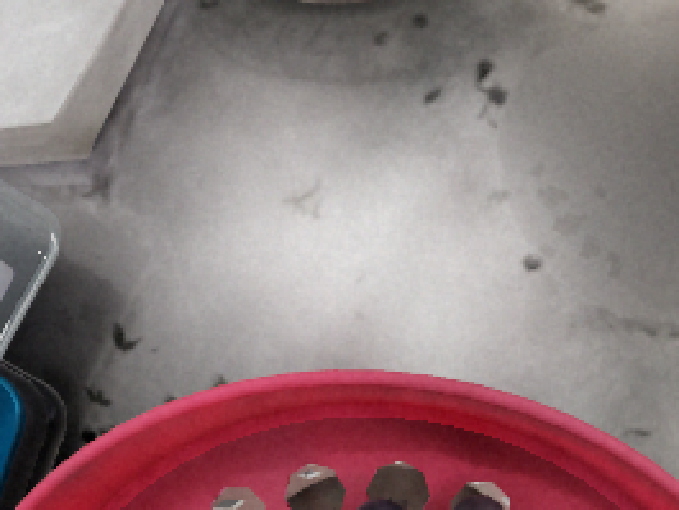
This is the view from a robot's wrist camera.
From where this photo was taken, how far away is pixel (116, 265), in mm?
308

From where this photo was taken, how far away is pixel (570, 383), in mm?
266

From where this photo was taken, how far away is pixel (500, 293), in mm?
281

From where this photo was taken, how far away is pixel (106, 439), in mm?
117

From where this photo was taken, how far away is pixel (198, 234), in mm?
307

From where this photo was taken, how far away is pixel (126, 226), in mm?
313

